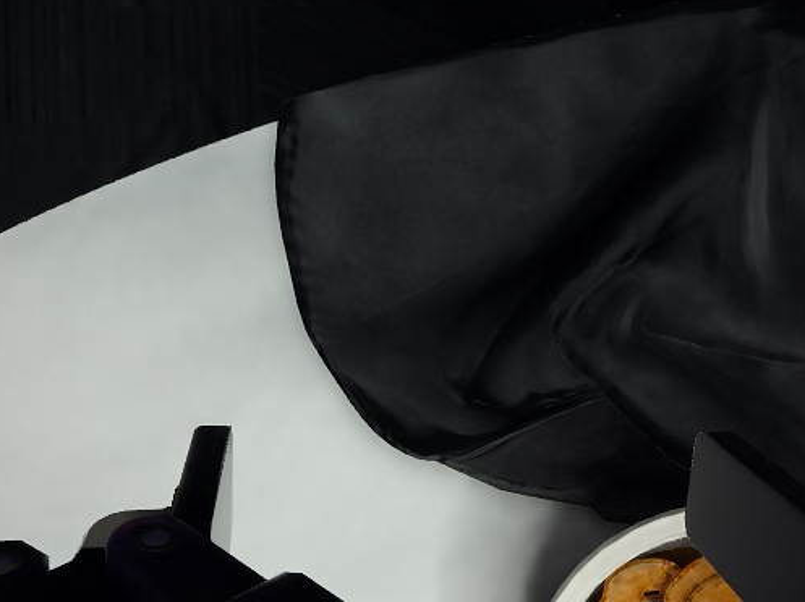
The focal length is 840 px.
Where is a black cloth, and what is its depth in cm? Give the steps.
Pixel: (572, 298)
Edge pixels: (594, 21), (621, 524)
Size in pixels = sqrt((621 - 594)^2 + (524 - 21)^2) = 504 px
Actual size ≈ 22.2 cm
Depth = focal length * actual size / size in pixels = 840 * 22.2 / 504 = 37.0 cm
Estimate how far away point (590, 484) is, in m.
0.363
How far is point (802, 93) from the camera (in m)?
0.373
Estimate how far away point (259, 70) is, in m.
1.154
